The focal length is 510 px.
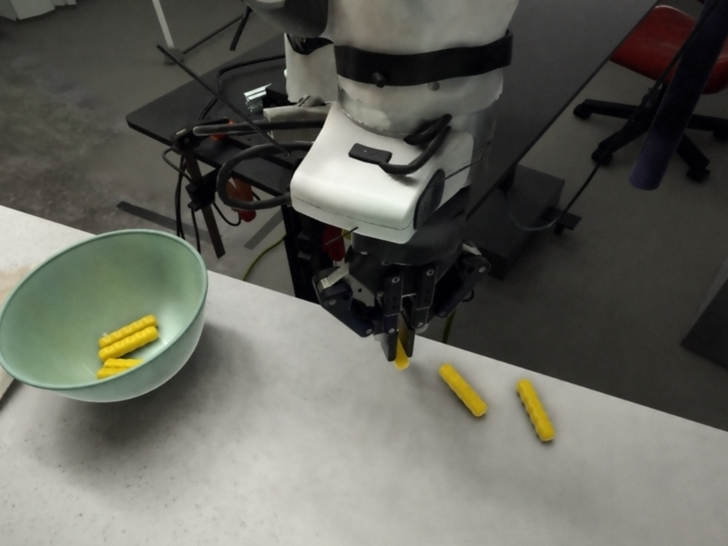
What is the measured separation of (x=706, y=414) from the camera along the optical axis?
52.50 inches

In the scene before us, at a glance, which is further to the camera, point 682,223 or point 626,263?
point 682,223

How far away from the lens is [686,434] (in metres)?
0.408

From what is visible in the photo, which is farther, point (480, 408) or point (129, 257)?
point (129, 257)

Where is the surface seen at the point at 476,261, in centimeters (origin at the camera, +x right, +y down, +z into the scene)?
(8.1, -0.8, 36.5)

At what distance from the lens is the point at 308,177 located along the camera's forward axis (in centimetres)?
24.2

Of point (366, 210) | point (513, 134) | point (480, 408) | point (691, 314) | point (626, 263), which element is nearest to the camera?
point (366, 210)

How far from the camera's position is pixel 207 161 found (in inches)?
30.71

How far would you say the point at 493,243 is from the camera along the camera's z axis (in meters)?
1.634

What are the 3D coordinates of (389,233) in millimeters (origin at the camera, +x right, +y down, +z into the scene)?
(12, -18, 232)

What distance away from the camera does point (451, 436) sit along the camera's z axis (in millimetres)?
414

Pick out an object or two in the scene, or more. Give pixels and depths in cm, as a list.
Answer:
- green bowl (142,266): 48.6 cm

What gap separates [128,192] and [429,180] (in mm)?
2113

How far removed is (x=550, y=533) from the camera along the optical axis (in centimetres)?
36.3

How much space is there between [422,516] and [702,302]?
5.119ft

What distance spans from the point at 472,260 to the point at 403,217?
15.4 centimetres

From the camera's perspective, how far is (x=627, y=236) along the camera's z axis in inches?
70.61

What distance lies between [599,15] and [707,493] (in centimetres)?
103.0
